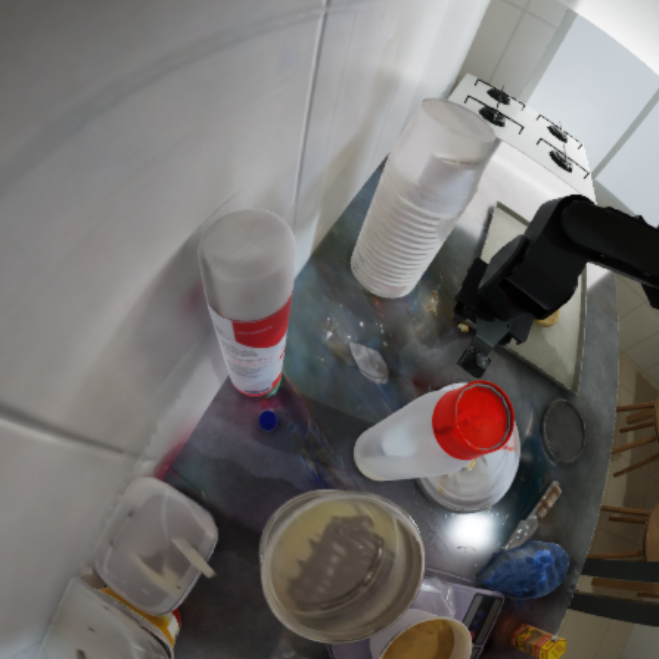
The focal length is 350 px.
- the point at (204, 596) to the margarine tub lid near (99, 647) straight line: 14 centimetres
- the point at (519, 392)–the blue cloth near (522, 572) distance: 26 centimetres
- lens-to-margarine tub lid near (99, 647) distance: 16 centimetres
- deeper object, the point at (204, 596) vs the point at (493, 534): The point at (493, 534)
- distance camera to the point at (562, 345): 51 centimetres
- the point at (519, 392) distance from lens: 46 centimetres
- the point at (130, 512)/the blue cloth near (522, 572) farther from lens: The blue cloth near (522, 572)
